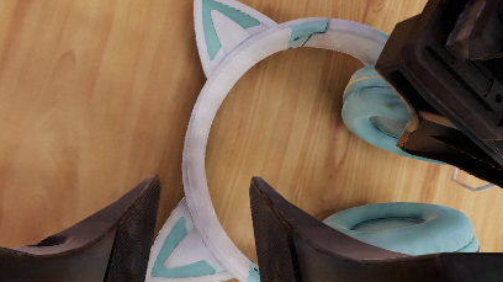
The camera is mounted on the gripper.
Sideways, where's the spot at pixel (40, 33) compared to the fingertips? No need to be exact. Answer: Estimate: 10 cm left.
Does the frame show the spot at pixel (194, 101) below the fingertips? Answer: No.
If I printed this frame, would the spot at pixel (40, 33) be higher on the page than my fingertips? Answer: Yes.
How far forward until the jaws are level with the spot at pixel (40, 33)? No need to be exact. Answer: Around 8 cm forward.
